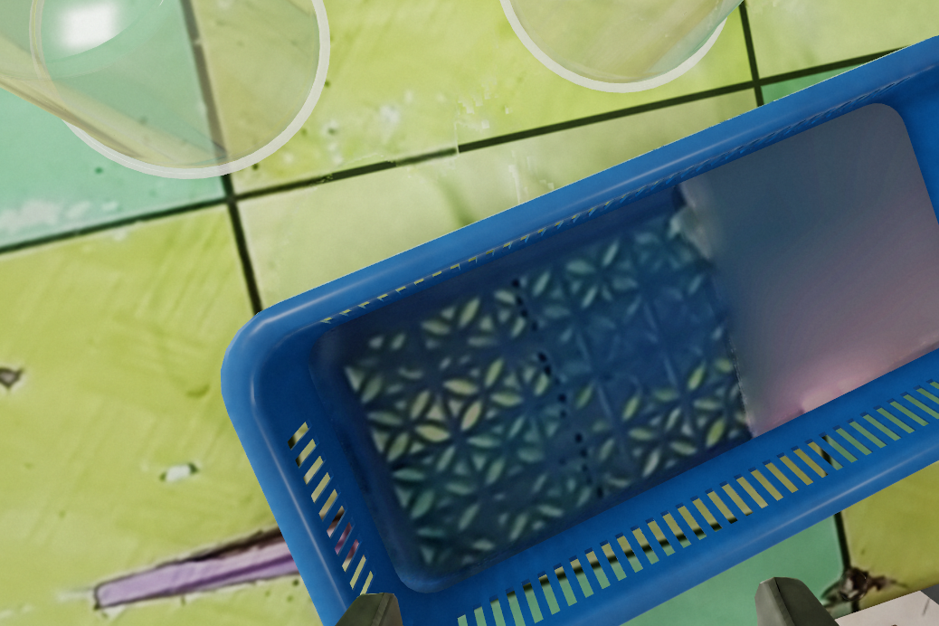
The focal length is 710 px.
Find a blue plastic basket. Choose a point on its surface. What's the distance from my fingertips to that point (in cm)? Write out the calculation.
Where the fingertips would meet: at (577, 615), depth ≈ 9.2 cm
Blue plastic basket: at (872, 261), depth ≈ 33.2 cm
Forward = object depth − fingertip depth = 33.2 − 9.2 = 24.0 cm
Right of the fingertips ≈ 15.1 cm
Down from the fingertips ≈ -3.2 cm
Distance = √(forward² + right² + down²) = √(24.0² + 15.1² + (-3.2)²) = 28.5 cm
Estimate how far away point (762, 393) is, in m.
0.324
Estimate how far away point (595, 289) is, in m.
0.309
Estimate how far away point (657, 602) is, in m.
0.271
